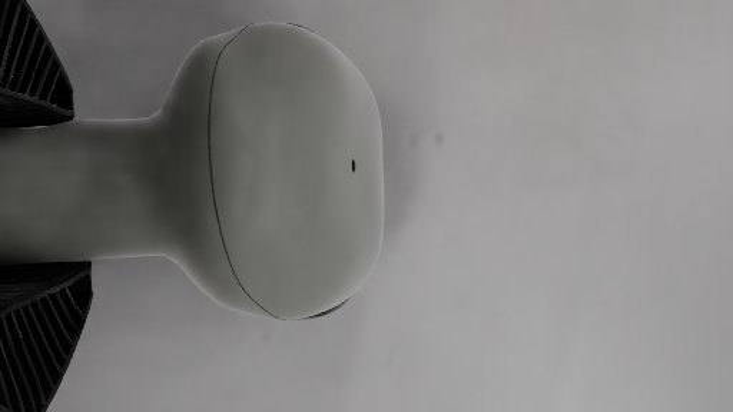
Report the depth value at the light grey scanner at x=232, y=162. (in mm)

Close to 148 mm.

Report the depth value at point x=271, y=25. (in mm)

Close to 174 mm.

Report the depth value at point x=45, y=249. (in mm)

Close to 168 mm.

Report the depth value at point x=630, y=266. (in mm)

Close to 294 mm.

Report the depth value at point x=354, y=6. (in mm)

Close to 262 mm.

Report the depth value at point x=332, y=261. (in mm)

Close to 172 mm.

